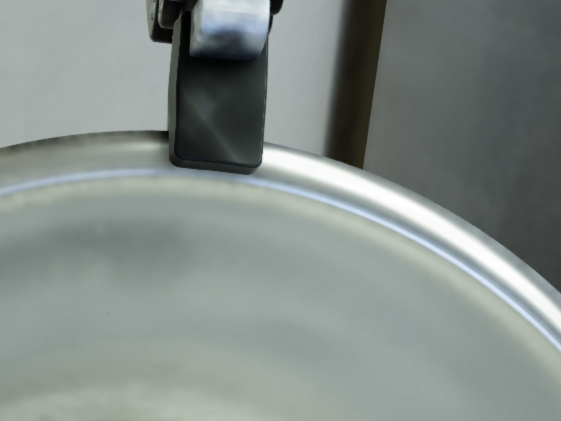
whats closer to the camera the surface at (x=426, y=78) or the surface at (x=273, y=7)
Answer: surface at (x=273, y=7)
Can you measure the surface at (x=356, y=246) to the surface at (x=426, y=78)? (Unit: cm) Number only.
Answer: 89
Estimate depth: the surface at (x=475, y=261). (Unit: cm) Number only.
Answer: 40
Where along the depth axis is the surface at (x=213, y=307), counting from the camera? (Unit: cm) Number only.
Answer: 45
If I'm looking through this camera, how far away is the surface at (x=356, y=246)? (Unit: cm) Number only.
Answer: 40
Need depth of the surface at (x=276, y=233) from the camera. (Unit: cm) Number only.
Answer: 41
